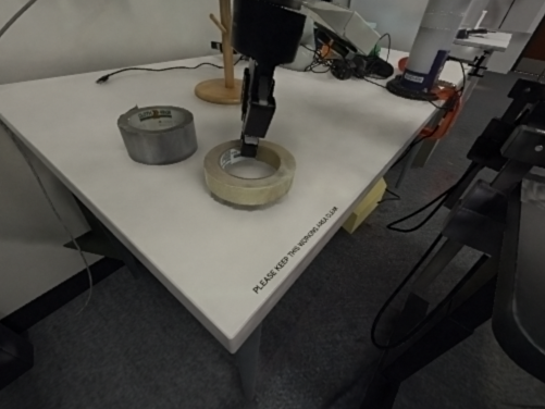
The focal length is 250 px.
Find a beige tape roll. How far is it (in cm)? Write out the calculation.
Pixel: (261, 191)
Endpoints: (204, 171), (295, 171)
Apparent span = 295 - 204 = 91 px
Actual span ≈ 10.8 cm
Depth = focal length · actual span / apparent span = 250 · 10.8 / 91 = 29.7 cm
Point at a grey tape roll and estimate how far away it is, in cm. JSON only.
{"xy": [172, 136], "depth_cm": 33.8}
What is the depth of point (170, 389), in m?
0.740
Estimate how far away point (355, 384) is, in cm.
78.7
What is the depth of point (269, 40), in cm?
24.1
